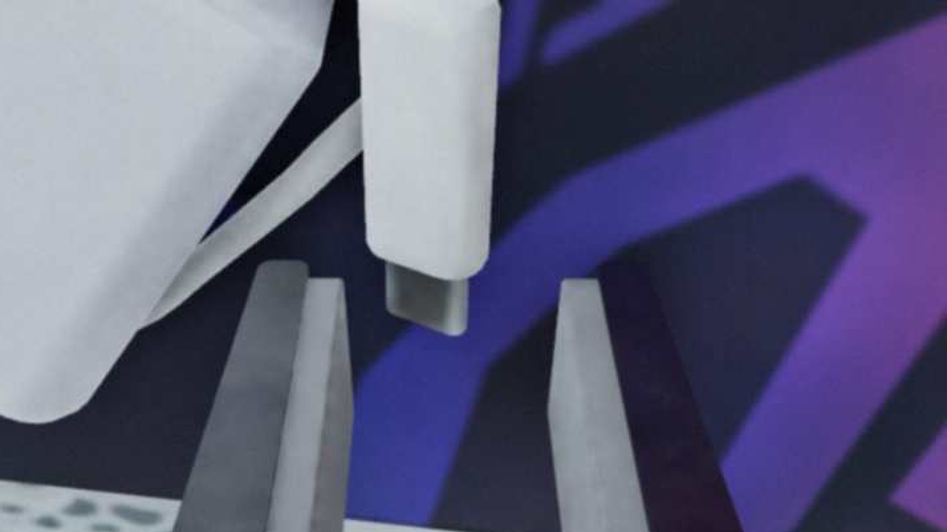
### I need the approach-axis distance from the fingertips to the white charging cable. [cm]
approx. 1.4 cm

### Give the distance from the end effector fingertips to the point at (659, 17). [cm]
approx. 4.2 cm

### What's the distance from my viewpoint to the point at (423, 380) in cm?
approx. 13.3 cm

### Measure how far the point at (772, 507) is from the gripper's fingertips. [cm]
approx. 8.7 cm

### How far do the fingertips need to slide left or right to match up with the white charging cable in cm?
left by 1.5 cm

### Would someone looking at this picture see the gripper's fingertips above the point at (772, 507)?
yes

